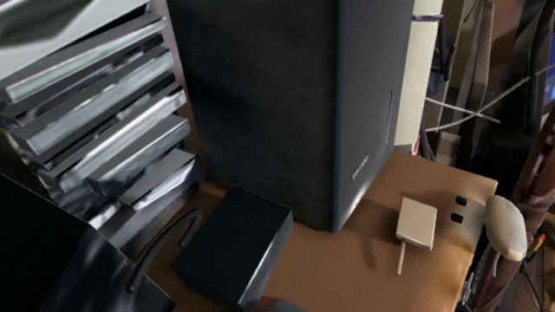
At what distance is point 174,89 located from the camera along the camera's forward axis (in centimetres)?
27.7

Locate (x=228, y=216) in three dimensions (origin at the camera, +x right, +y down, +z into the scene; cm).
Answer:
(-3.2, 4.0, 27.6)

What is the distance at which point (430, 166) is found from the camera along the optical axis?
34.2 cm

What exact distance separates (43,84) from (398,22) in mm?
199

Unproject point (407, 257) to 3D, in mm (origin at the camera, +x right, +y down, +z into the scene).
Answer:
(86, 67, 277)

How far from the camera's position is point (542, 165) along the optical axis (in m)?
0.530

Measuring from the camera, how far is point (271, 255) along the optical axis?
0.260 metres

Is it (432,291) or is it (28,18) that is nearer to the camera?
(28,18)

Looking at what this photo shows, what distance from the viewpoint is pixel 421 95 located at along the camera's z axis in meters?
0.331

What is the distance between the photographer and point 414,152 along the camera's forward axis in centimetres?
46.0

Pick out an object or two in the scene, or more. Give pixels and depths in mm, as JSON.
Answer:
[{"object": "small rounded off-white block", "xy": [512, 237], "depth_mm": 264}]

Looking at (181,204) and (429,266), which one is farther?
(181,204)

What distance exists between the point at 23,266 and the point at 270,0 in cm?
15.9

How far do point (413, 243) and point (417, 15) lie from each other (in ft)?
0.510

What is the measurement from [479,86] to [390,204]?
1.523 ft

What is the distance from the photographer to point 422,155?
485 mm

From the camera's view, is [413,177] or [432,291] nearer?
[432,291]

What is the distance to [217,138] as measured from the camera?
0.989ft
